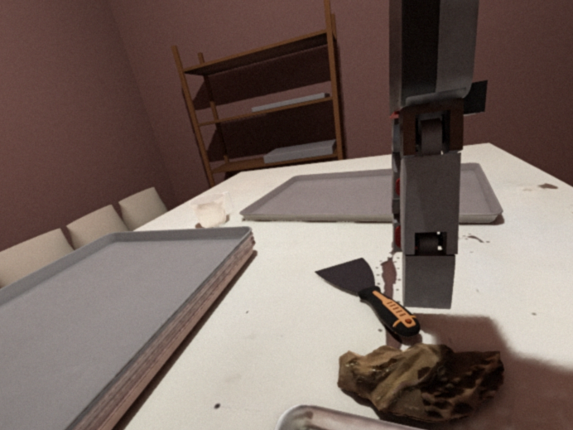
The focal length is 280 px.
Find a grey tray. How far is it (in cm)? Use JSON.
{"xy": [332, 204], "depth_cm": 85.2}
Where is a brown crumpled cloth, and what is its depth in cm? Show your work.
Pixel: (419, 395)
Edges: (415, 419), (424, 344)
Span in the image = √((424 − 415)² + (419 − 344)²) = 76 px
True span ≈ 7.4 cm
Distance from the camera = focal length × true span ÷ span in the image = 280 × 7.4 ÷ 76 = 27.3 cm
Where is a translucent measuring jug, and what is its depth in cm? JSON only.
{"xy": [208, 207], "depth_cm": 82.5}
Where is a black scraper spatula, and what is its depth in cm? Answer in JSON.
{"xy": [347, 278], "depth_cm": 47.6}
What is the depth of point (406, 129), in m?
0.196
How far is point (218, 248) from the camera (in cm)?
62.3
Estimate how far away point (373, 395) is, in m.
0.267
